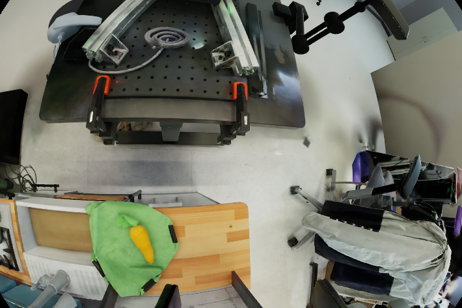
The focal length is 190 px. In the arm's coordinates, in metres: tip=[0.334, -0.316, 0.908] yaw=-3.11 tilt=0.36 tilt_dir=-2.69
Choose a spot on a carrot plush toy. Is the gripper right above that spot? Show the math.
Carrot plush toy: at (140, 234)
Going straight down, the gripper lands at: (177, 190)
Offset right in the picture ~ -0.116 m
Offset up in the picture ~ -0.062 m
Picture right, in the arm's axes = (cos(yaw), sin(yaw)) = (cos(-3.11), sin(-3.11)) = (-1.000, -0.032)
Picture up, in the arm's axes = (-sin(yaw), cos(yaw)) = (0.032, -1.000)
Move = offset right * picture right + offset up * picture up = -0.116 * (-1.000, -0.032) + (-0.062) * (0.032, -1.000) = (0.114, 0.066) m
Goal = tip + move = (0.334, -0.316) + (0.114, 0.066) = (0.448, -0.250) m
Length of the move = sqrt(0.114**2 + 0.066**2) = 0.132 m
Lined up (within 0.02 m)? 0.132 >= 0.02, so no
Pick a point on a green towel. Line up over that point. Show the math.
Green towel: at (142, 275)
Going straight down, the gripper lands at: (177, 190)
Offset right in the picture ~ -0.131 m
Offset up in the picture ~ -0.188 m
Picture right, in the arm's axes = (cos(yaw), sin(yaw)) = (cos(-3.11), sin(-3.11)) = (-1.000, -0.032)
Picture up, in the arm's axes = (-sin(yaw), cos(yaw)) = (0.032, -1.000)
Move = offset right * picture right + offset up * picture up = -0.131 * (-1.000, -0.032) + (-0.188) * (0.032, -1.000) = (0.125, 0.192) m
Goal = tip + move = (0.334, -0.316) + (0.125, 0.192) = (0.459, -0.124) m
Length of the move = sqrt(0.125**2 + 0.192**2) = 0.229 m
Lined up already (within 0.02 m)? 0.229 >= 0.02, so no
